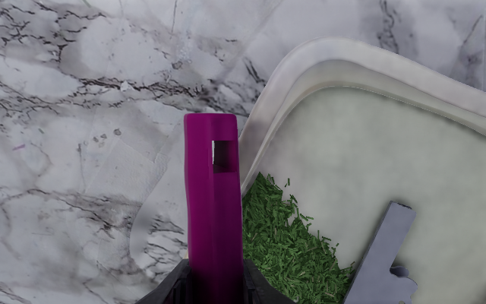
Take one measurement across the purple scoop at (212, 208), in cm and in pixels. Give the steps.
Physical size ≈ 2.1 cm
Edges: (187, 209), (242, 207)
Apparent size = √((242 − 187)² + (209 − 207)²) = 55 px
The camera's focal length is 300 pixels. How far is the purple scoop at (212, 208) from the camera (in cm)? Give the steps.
Depth = focal length × physical size / apparent size = 300 × 2.1 / 55 = 11.5 cm
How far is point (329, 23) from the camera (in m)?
0.22
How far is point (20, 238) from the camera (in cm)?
27.4
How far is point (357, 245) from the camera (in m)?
0.26
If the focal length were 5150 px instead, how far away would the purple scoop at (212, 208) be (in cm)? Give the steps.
Depth = focal length × physical size / apparent size = 5150 × 2.1 / 55 = 196.6 cm
